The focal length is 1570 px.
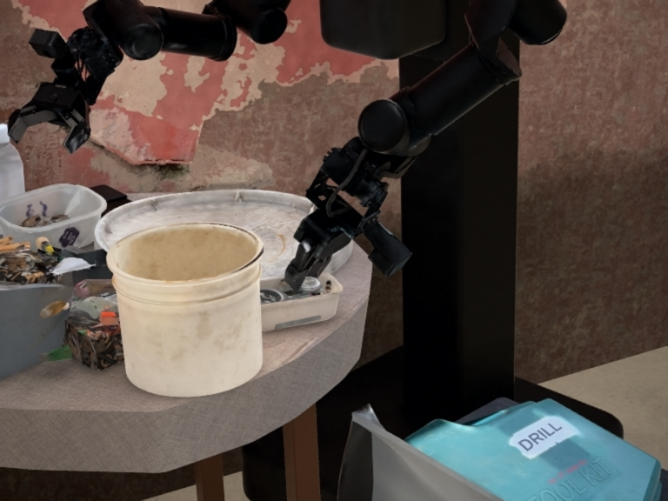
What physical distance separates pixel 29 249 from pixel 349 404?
2.702 ft

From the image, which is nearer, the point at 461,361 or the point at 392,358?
the point at 461,361

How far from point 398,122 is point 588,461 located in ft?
1.929

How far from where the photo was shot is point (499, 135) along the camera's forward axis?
287.5cm

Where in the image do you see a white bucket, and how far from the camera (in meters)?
(203, 291), 2.145 meters

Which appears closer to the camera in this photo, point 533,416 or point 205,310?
point 205,310

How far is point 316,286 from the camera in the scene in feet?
7.822

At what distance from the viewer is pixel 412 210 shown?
293.1 centimetres

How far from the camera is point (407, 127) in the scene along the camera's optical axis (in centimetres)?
219.6

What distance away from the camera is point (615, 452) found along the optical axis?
236.0cm

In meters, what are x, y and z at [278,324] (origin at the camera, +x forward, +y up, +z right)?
(2.387, -0.113, -0.084)

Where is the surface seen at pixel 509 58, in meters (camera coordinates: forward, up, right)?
(2.180, 0.265, 0.243)

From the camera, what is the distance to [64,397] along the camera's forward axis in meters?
2.219

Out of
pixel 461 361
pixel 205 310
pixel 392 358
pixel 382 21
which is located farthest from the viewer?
pixel 392 358

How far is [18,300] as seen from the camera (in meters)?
2.252

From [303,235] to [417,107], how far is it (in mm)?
268

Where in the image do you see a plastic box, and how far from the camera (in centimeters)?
[270, 313], 237.1 centimeters

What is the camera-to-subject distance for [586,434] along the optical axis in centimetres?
240.6

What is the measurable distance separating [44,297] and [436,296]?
910 millimetres
